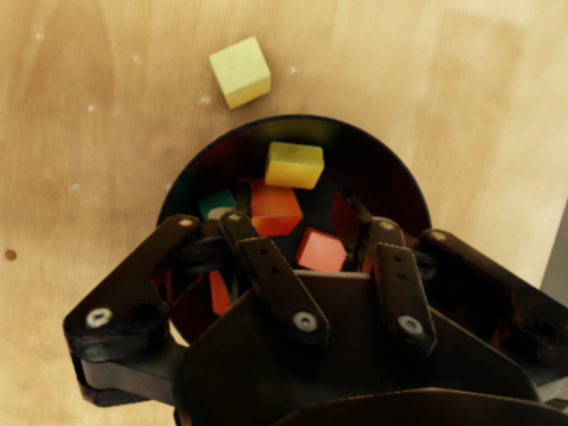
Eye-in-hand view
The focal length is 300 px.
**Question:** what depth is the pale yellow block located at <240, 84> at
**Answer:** 19.8cm.

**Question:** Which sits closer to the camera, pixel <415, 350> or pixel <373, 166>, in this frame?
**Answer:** Pixel <415, 350>.

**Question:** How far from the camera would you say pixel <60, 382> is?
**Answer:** 24.7cm.

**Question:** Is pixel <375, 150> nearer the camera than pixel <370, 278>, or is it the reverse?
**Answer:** Pixel <370, 278>.

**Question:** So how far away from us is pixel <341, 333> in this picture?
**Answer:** 7.8cm.

